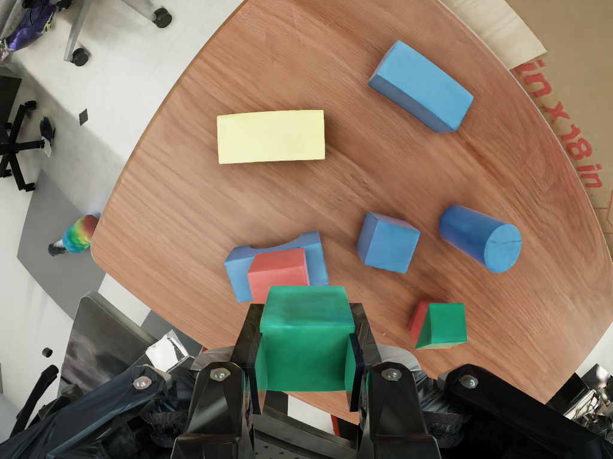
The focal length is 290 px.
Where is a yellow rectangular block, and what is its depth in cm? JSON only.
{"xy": [292, 136], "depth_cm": 15.2}
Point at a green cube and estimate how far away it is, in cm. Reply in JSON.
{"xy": [315, 325], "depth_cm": 8.4}
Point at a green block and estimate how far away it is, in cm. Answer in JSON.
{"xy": [436, 330], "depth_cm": 17.0}
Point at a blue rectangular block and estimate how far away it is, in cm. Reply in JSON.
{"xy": [407, 71], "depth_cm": 14.4}
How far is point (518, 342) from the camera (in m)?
0.23
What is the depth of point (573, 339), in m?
0.24
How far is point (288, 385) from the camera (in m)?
0.09
